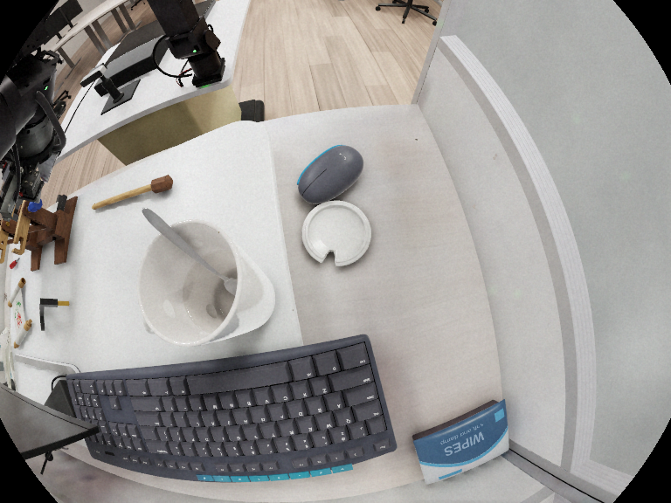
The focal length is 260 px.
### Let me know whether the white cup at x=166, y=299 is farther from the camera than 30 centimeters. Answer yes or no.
no

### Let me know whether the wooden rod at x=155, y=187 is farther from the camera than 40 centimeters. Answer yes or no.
no

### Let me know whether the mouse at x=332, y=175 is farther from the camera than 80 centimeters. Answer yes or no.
no

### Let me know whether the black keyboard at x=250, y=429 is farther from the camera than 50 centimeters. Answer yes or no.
no

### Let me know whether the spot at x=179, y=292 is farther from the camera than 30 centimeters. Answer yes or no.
no

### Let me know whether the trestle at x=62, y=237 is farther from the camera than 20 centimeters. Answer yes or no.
yes

